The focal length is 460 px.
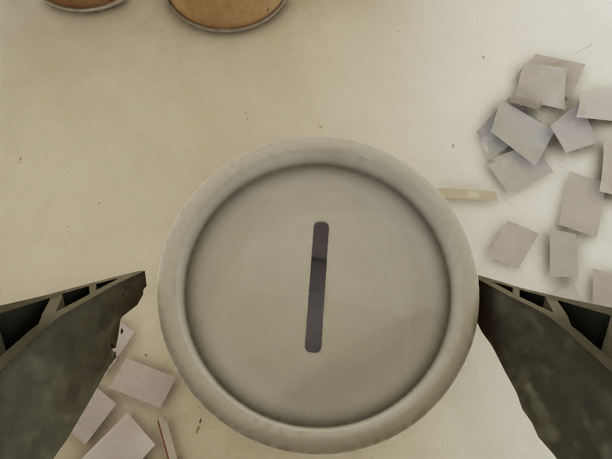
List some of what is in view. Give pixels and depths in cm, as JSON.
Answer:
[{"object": "paper scrap", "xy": [566, 261], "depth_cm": 21.1}, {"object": "flat paper rectangle", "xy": [131, 384], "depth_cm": 19.3}]

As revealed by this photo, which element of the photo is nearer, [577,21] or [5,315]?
[5,315]

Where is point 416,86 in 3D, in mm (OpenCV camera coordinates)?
(59, -77, 247)

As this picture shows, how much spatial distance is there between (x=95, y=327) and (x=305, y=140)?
6.3cm

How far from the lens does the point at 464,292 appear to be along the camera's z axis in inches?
4.03

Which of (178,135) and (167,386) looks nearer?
(167,386)

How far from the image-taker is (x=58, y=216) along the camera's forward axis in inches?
8.67

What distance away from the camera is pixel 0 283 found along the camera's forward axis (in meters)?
0.21

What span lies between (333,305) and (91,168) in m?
0.17

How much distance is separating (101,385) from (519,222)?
0.20m

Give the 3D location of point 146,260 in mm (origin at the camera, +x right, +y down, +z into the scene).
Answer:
(-74, 14, 214)

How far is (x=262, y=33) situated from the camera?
25.7cm

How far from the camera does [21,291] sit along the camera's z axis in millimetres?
208

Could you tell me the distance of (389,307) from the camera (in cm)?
10.9

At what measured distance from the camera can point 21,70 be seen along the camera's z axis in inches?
9.74

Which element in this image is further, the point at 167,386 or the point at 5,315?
the point at 167,386

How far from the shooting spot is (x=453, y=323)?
0.10 metres
